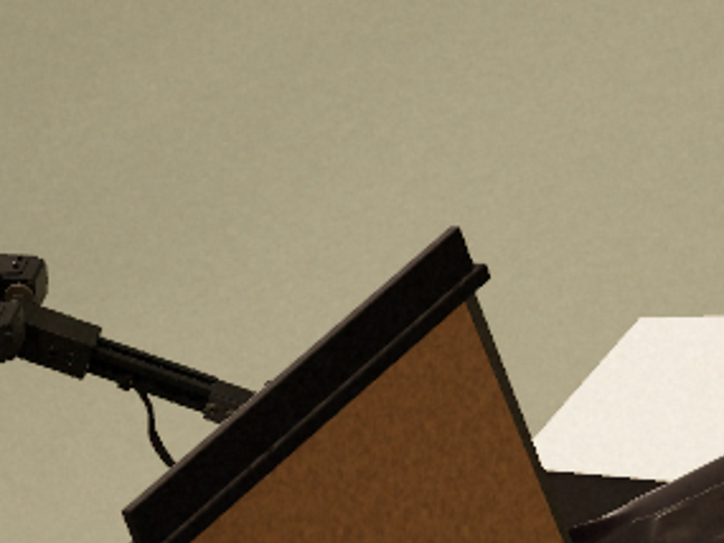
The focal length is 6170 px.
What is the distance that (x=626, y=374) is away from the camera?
4775 millimetres

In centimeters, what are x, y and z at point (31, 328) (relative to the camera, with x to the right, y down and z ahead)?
(-22.2, 3.8, 415.4)

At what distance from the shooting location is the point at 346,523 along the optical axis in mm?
3959

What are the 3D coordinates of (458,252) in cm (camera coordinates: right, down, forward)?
(6.3, -1.2, 402.4)

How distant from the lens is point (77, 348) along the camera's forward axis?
4154 millimetres

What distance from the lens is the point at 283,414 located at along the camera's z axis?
3910mm

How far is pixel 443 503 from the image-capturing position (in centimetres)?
402.6

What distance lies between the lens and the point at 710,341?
188.07 inches

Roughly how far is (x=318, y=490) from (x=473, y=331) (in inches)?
6.89

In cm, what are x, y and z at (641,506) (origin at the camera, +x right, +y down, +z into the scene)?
(20.5, 17.2, 451.9)

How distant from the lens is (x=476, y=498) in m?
4.049

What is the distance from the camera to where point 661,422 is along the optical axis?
468.3 cm

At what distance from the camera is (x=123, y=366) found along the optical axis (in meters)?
4.158
